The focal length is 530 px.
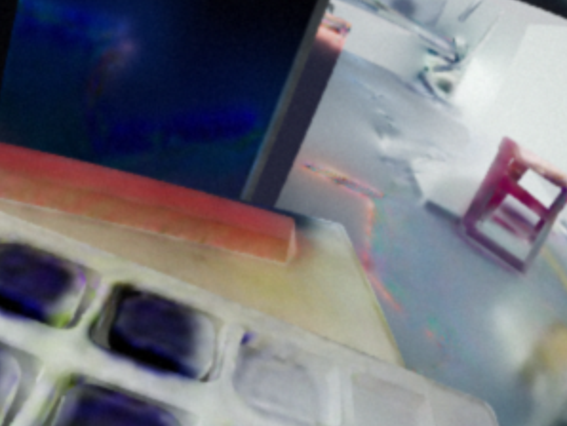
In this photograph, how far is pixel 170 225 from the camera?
1.077 ft

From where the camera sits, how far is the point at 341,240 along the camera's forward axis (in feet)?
1.550

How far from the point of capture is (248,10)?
1.366ft

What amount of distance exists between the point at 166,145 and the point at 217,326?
0.260 m

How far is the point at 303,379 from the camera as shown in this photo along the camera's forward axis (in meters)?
0.249

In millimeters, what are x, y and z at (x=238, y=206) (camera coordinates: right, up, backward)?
(-32, 5, -382)

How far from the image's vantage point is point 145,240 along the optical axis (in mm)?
313

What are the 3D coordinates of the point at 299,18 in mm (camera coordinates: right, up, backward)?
(18, 158, -415)

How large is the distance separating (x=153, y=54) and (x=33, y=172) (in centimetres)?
19.0

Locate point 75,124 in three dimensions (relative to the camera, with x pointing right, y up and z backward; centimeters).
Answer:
(-19.0, 8.7, -46.5)

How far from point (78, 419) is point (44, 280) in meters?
0.071

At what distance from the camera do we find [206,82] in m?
0.441

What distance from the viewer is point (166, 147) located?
46.5 centimetres

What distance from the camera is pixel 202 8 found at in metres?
0.419

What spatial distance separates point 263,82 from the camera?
43.6 cm
